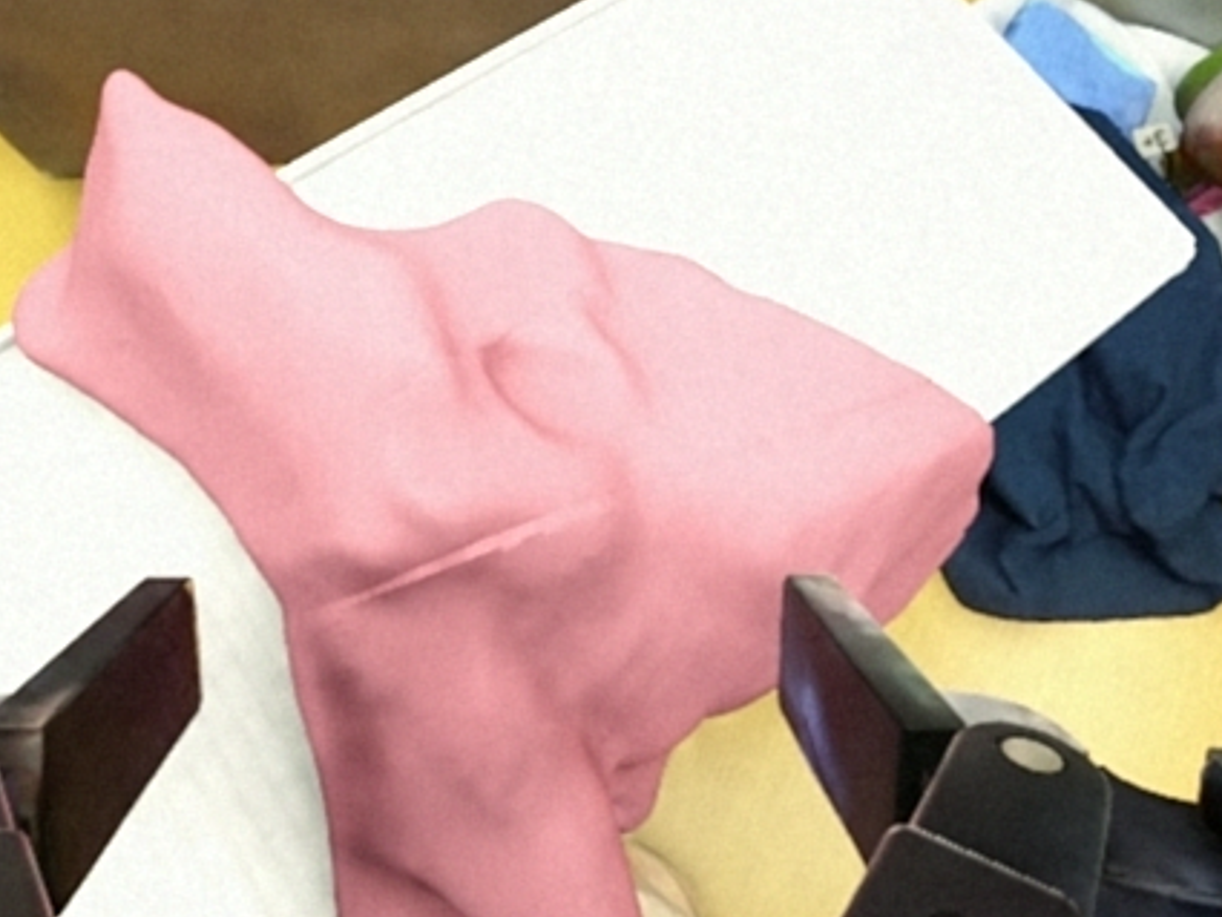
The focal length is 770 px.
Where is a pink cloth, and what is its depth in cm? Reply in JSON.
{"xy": [559, 524], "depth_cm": 14.1}
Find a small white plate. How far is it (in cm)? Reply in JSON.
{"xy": [999, 1], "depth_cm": 55.1}
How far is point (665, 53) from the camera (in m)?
0.229
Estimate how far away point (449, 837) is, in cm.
14.2
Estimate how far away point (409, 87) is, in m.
0.483
